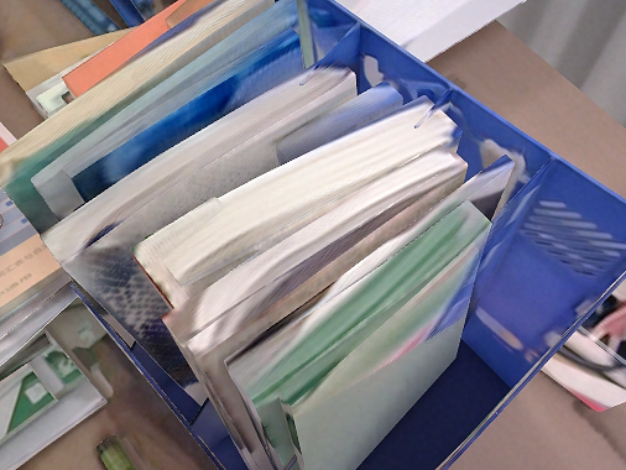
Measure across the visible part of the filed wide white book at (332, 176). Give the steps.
Actual span ≈ 19.6 cm
Opposite edges: (164, 264), (448, 117)
Span in pixels = √((448 − 164)² + (264 − 117)²) = 320 px
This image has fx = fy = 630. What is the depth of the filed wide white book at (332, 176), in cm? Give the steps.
Distance = focal length × actual span ÷ span in pixels = 630 × 19.6 ÷ 320 = 38.6 cm
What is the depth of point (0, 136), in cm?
55.3
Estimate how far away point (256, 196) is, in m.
0.372
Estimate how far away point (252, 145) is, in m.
0.400
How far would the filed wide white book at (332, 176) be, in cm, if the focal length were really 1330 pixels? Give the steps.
Distance = focal length × actual span ÷ span in pixels = 1330 × 19.6 ÷ 320 = 81.5 cm
